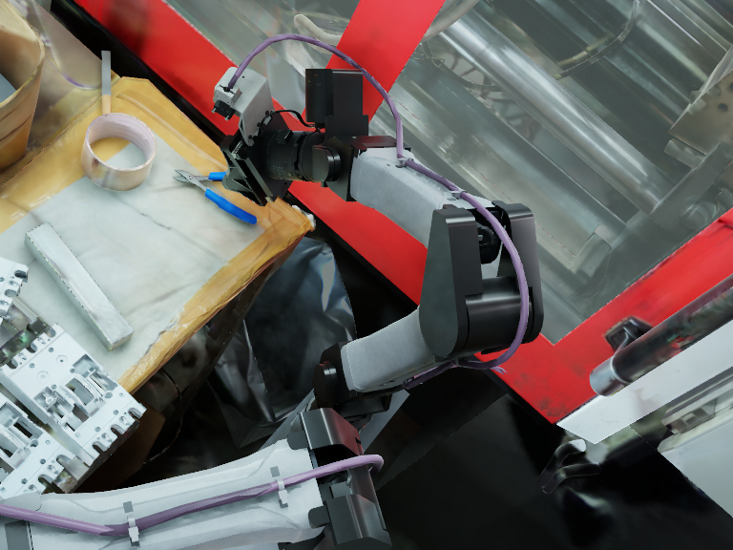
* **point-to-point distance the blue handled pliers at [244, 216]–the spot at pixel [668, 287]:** 54.0 cm
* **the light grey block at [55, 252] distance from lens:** 112.0 cm
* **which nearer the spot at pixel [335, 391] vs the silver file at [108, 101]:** the spot at pixel [335, 391]
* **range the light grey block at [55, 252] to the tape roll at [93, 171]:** 12.8 cm
